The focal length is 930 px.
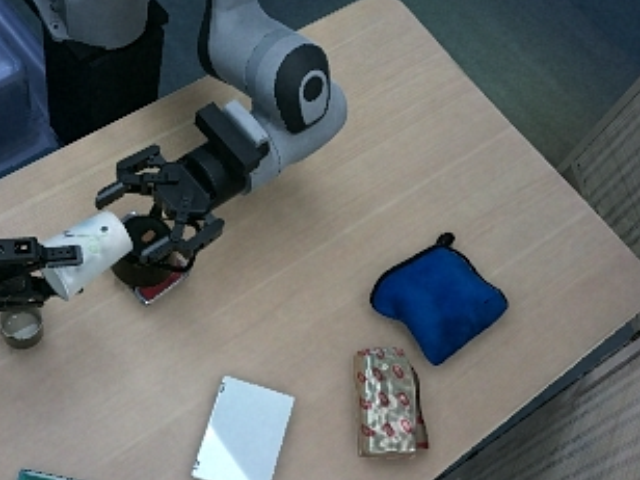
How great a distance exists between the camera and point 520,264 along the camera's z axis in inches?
56.42

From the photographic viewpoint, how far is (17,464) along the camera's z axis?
1136mm

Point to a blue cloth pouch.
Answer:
(443,296)

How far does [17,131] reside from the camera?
148.3 centimetres

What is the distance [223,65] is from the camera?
1.127 m

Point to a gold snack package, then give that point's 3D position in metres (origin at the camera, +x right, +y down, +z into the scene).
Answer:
(391,370), at (0.097, 0.178, 1.268)

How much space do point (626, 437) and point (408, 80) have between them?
68.9cm

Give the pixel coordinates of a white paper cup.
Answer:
(94, 242)

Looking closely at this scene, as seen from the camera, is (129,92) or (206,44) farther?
(129,92)

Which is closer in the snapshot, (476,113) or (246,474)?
(246,474)

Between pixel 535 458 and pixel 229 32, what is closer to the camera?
pixel 229 32

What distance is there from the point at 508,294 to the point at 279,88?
1.738 feet

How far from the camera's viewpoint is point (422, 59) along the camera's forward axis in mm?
1581

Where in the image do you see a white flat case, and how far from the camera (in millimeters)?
[237, 437], 1195 millimeters

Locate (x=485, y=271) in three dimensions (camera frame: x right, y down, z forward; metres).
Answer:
(0.249, 0.047, 1.414)

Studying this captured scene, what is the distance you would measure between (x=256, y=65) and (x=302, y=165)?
0.359 m

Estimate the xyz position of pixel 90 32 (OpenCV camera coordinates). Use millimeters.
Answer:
(-351, -318, 1412)

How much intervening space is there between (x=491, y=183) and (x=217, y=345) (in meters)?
0.526

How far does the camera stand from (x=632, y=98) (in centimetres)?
203.1

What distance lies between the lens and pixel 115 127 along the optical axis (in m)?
1.390

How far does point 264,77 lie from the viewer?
108.0cm
